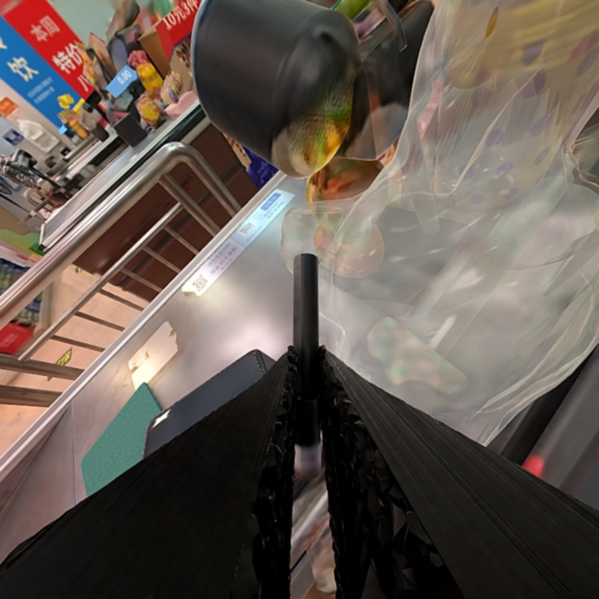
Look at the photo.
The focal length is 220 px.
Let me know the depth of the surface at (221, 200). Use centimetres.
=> 120.6 centimetres
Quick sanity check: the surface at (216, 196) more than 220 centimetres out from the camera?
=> no
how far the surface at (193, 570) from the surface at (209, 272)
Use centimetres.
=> 53.7 centimetres
